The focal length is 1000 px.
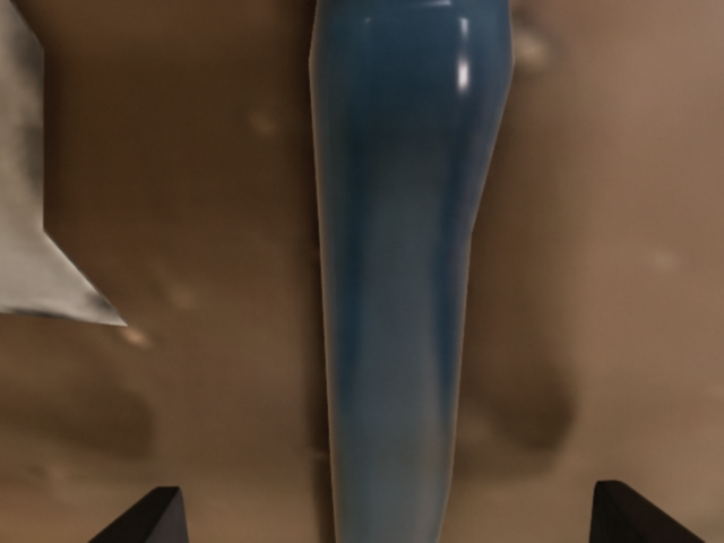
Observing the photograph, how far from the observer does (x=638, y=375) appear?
0.368ft

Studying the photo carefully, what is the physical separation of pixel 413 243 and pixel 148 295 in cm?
3.3

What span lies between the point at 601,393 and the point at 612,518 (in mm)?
16

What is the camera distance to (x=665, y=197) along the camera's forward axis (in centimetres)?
9.3

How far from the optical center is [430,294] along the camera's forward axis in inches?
3.39

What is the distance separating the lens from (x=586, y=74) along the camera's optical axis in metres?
0.082

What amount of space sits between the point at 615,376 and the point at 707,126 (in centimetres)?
3.5

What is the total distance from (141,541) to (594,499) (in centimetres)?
5.0

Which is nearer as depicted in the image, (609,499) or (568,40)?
(568,40)

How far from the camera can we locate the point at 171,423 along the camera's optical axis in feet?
0.387

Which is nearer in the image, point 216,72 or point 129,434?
point 216,72

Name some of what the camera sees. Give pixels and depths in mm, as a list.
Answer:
- knife (372, 119): 72 mm

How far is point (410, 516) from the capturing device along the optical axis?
114mm

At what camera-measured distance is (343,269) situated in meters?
0.085

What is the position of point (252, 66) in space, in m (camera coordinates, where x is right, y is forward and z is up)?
(-0.009, 0.081, 0.017)

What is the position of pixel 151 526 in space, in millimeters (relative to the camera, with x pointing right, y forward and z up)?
(-21, 99, -25)

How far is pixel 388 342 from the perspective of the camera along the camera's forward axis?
91 millimetres
